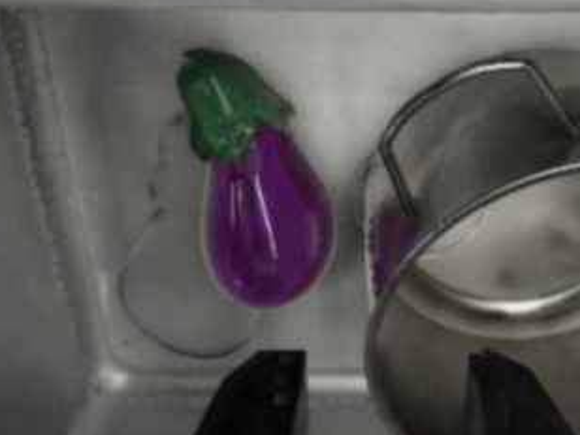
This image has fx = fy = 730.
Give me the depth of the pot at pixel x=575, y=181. 7.9 inches.
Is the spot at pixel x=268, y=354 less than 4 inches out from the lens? no
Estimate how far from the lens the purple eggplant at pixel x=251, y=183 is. It's 7.4 inches away.
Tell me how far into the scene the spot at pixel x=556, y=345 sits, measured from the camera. That's 8.4 inches.
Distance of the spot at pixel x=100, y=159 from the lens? Depth: 8.1 inches.
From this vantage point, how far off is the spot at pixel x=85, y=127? About 7.9 inches.
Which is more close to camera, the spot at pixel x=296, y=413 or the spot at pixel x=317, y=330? The spot at pixel x=296, y=413, it seems.
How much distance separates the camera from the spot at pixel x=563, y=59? Estimated at 6.6 inches.
